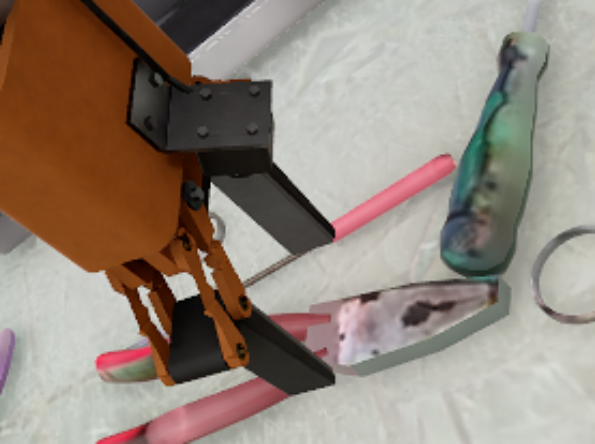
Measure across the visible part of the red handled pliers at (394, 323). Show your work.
Actual size ~ 3.3 cm
Opposite edges: (387, 289), (403, 364)
Size in pixels = sqrt((403 - 387)**2 + (364 - 289)**2) = 77 px
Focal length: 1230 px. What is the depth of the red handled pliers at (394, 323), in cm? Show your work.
Depth = focal length * actual size / size in pixels = 1230 * 3.3 / 77 = 52.7 cm
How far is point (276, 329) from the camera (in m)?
0.45
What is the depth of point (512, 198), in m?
0.51
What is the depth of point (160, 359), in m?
0.42
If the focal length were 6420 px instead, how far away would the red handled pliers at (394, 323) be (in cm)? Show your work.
Depth = focal length * actual size / size in pixels = 6420 * 3.3 / 77 = 275.1 cm
